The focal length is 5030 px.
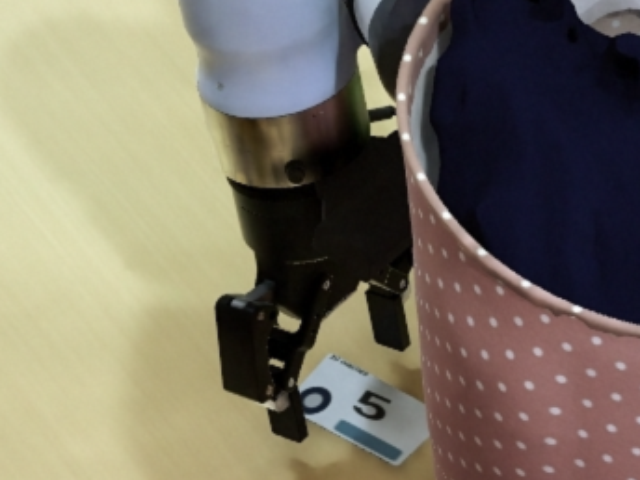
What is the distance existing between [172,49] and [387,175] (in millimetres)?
415

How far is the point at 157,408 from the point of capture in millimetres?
2834

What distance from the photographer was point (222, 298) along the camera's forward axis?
2.73m

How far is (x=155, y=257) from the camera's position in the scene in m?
2.93

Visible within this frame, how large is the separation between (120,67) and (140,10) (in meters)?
0.06

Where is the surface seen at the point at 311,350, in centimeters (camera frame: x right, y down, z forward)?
(-0.5, 6.3, 286.6)

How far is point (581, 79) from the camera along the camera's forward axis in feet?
7.70

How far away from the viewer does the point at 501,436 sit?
2300 mm

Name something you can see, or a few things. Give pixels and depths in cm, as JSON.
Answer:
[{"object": "white card", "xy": [354, 395], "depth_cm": 283.5}]

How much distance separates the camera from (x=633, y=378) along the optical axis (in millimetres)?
2237

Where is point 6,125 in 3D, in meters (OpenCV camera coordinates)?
(-0.188, -0.069, 3.015)

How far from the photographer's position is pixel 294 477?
2792 mm

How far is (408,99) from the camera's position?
234.0 cm
